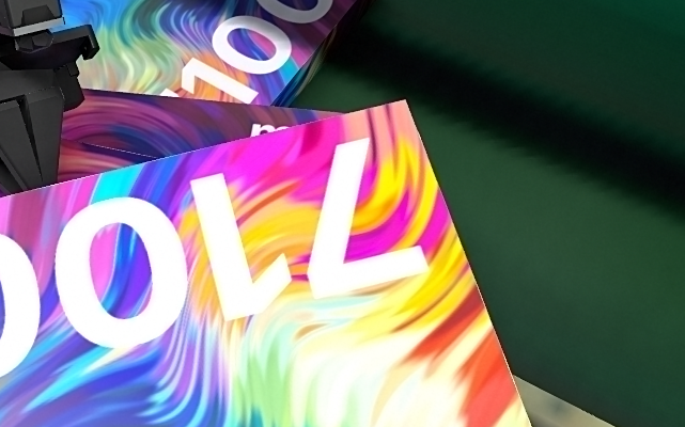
Question: How far back from the lens is the surface at 594,343? Use cm.
Answer: 83.9

Question: Which has the lower depth value, the surface at 168,100 or the surface at 337,345?
Answer: surface at 337,345

Question: Distance, the surface at 187,119 to the surface at 168,100? Use cm.
Answer: 2.0

Question: Distance from camera to the surface at 187,119: does it exceed 130 cm?
Answer: No

Question: please estimate depth for the surface at 323,141
Use cm.
Answer: 48.7

Question: Work out how far the surface at 557,195 is from the camera's viewpoint. Use cm.
Answer: 90.3

Question: How far off is the surface at 594,343 from the surface at 323,141? Use cm.
Answer: 42.9

Question: The surface at 587,199 from the surface at 337,345, distance? Use cm.
Answer: 51.1

